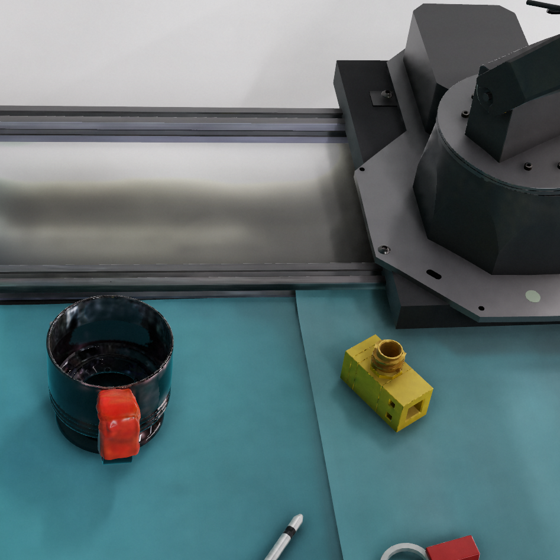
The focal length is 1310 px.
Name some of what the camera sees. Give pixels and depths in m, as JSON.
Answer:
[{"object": "ring", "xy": [462, 553], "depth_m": 0.742}, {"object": "yellow block", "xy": [385, 376], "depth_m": 0.811}, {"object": "black cup", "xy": [143, 342], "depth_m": 0.804}]

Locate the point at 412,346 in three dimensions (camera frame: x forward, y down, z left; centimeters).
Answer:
(87.0, 4.4, -8.8)

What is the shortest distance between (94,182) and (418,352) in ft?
0.901

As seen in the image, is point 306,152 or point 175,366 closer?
point 175,366

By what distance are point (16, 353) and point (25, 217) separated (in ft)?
0.439

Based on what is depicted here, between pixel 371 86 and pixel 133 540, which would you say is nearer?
pixel 133 540

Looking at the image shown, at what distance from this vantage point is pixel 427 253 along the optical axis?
2.896ft

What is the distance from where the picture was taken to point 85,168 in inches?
38.30

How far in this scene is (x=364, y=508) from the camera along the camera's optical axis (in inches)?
30.44

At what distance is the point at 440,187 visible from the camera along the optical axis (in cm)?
86.6

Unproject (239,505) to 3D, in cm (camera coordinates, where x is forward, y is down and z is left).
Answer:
(76.7, 13.3, 2.4)

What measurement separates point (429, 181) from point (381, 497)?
0.746 ft

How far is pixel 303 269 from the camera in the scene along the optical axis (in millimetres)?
891

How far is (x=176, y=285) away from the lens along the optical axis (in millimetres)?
870

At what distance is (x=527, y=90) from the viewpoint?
0.785 metres

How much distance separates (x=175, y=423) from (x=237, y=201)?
0.217 meters

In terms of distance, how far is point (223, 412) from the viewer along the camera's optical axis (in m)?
0.815

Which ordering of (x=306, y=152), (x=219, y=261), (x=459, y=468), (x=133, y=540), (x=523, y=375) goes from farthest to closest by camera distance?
(x=306, y=152) → (x=219, y=261) → (x=523, y=375) → (x=459, y=468) → (x=133, y=540)
